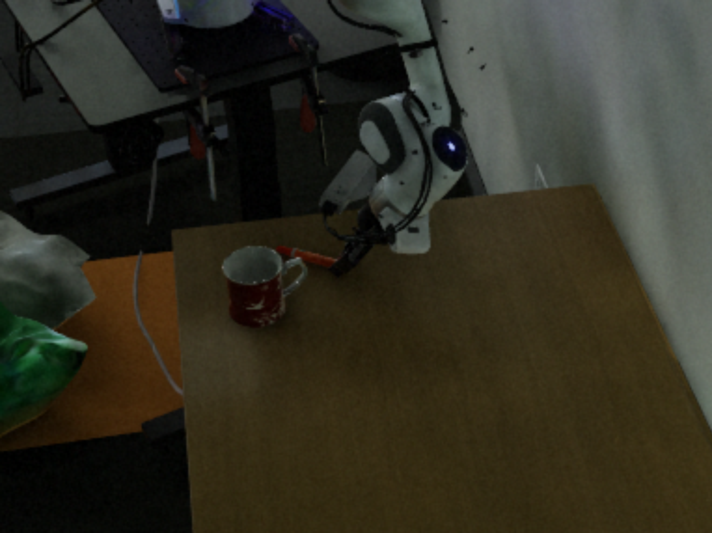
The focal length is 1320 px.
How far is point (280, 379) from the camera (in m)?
2.02
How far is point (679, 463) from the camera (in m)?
1.91
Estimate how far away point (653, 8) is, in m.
2.00
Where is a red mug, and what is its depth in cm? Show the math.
Position in the image: (263, 274)
Opposite edges: (261, 246), (273, 324)
Apparent size = √((273 − 261)² + (324 − 246)²) = 79 px
Physical size ≈ 12.6 cm
Distance from the camera = focal length × physical size ÷ apparent size = 1320 × 12.6 ÷ 79 = 210.5 cm
